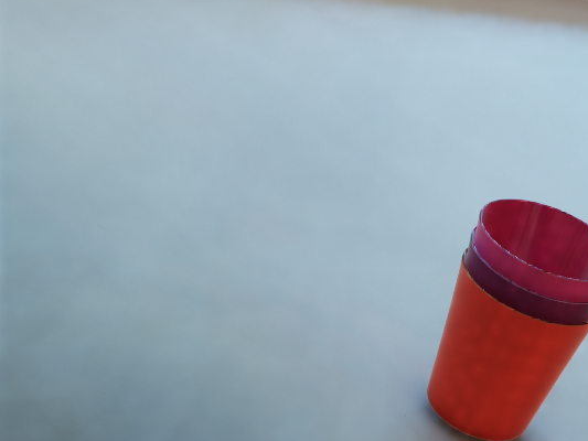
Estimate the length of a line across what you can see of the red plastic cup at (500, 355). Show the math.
Real size ≈ 6.4 cm
Edges: (443, 331), (556, 379)
Apparent size = √((556 − 443)² + (379 − 331)²) = 123 px
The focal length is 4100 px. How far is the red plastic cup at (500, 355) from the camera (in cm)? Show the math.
Distance = focal length × real size ÷ apparent size = 4100 × 6.4 ÷ 123 = 213.3 cm
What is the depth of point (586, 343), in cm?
229.2
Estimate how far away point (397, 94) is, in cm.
247.6
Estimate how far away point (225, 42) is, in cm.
244.1
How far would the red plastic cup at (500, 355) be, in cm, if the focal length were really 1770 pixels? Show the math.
Distance = focal length × real size ÷ apparent size = 1770 × 6.4 ÷ 123 = 92.1 cm
